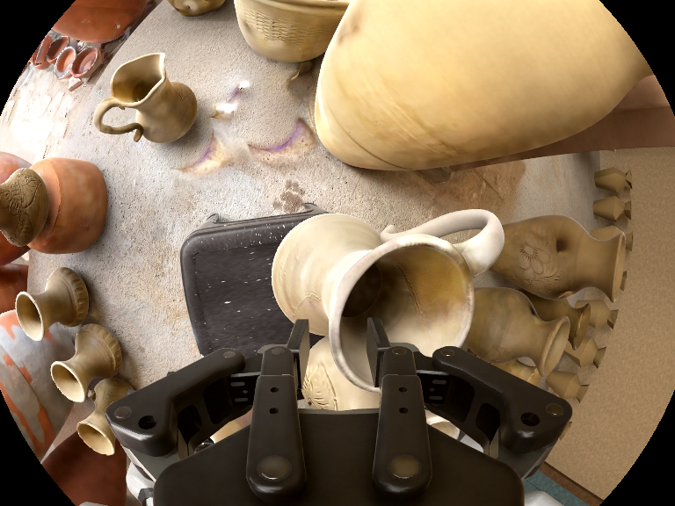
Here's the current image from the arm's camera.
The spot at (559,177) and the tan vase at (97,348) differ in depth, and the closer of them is the tan vase at (97,348).
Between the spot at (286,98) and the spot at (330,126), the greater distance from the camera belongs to the spot at (286,98).
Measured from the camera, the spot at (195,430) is 2.4 in away.
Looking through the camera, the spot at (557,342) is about 20.5 in away.
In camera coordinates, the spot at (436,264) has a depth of 7.1 in.
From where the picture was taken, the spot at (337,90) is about 13.9 in away.
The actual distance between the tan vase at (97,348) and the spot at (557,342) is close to 51.6 in.
